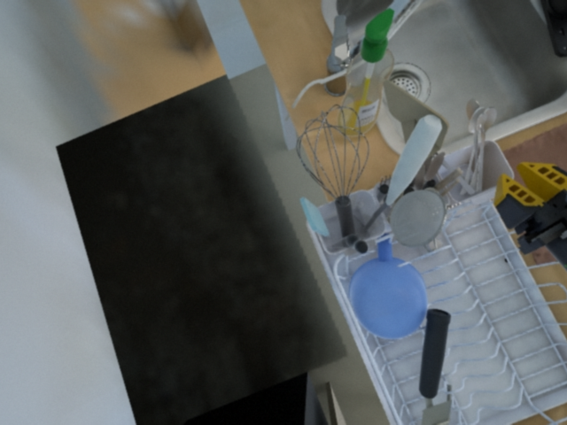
distance camera the strainer @ (424, 220)
a: 1.01 m b: 0.50 m
b: 0.50 m
what is the distance from camera to the blue round utensil @ (372, 292) minus the distance to the long flat utensil @ (419, 146)
a: 0.12 m b: 0.24 m
a: 0.12 m
Estimate how far from the lens the long spoon @ (482, 118) is.
a: 0.53 m b: 0.37 m
a: 0.53 m
From this vantage point, how far off is the spot at pixel (332, 421)?
a: 1.07 m b: 0.12 m c: 0.25 m d: 0.52 m
a: 1.07 m
What's the length of the vector from the long spoon @ (482, 118) to the long flat utensil @ (419, 146)?
a: 0.14 m b: 0.06 m
a: 0.14 m
Need depth of the spot at pixel (299, 395) from the camera.
a: 1.22 m b: 2.65 m
a: 1.22 m
distance camera the spot at pixel (140, 395)
a: 3.05 m b: 0.79 m c: 1.55 m d: 6.01 m
c: 1.55 m
